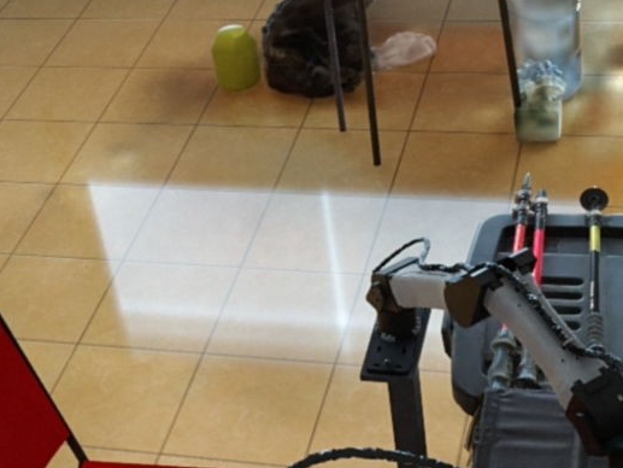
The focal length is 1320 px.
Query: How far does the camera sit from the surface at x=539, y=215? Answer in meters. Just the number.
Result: 2.40
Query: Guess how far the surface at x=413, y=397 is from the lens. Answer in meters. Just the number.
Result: 2.17
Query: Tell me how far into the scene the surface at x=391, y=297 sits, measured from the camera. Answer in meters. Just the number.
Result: 2.00
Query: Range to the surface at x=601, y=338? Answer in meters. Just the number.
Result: 2.12
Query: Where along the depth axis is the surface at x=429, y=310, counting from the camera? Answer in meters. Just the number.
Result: 2.15
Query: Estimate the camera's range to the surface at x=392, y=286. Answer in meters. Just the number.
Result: 1.98
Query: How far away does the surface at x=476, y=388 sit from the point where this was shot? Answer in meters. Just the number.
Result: 2.10
